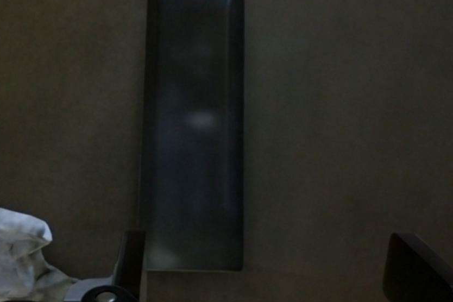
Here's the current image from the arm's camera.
Is the black remote less than 8 in from the gripper's fingertips? Write 1 for yes and 0 for no. -> 1
Should the end effector go left or right so it's aligned with the spot at pixel (171, 193)? -> left
depth of the spot at pixel (171, 193)
(Unit: inches) -> 9.4
whats the distance to the spot at pixel (48, 203) from the gripper fingers
(Unit: inches) -> 6.5
